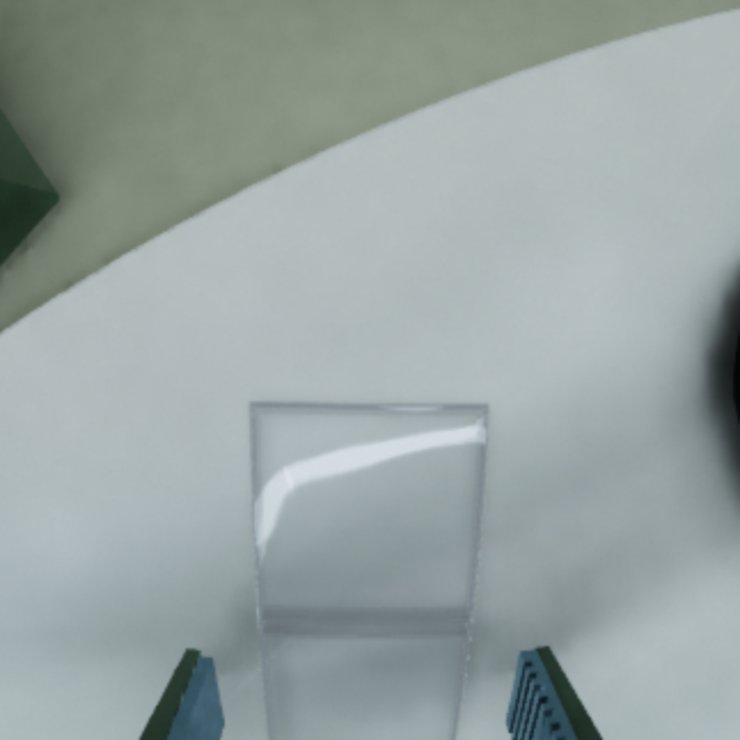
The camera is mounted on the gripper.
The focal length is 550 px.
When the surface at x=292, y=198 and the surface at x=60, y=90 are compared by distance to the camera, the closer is the surface at x=292, y=198.
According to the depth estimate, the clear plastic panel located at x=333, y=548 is 116 millimetres from the camera.
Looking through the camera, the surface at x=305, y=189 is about 108 millimetres away.
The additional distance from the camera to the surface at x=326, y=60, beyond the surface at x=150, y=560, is 670 millimetres.
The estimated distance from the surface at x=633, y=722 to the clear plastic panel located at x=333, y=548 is 118 millimetres.
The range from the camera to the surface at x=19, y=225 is 714 millimetres.
